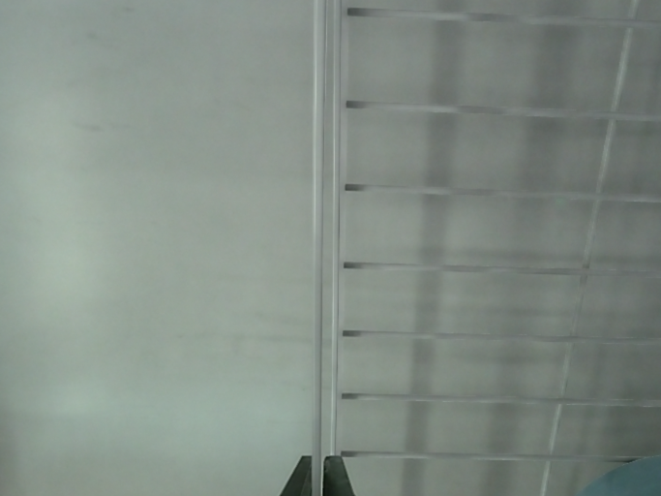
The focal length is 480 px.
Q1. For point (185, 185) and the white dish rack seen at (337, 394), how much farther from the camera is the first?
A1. 0.036 metres

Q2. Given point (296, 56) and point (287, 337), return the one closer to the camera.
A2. Point (296, 56)

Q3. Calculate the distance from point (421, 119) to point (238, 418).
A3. 0.169 metres

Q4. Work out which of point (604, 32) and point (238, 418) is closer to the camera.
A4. Point (604, 32)

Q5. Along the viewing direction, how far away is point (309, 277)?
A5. 0.217 metres

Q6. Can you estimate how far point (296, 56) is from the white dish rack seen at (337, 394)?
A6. 0.128 metres

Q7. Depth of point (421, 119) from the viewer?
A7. 0.193 metres

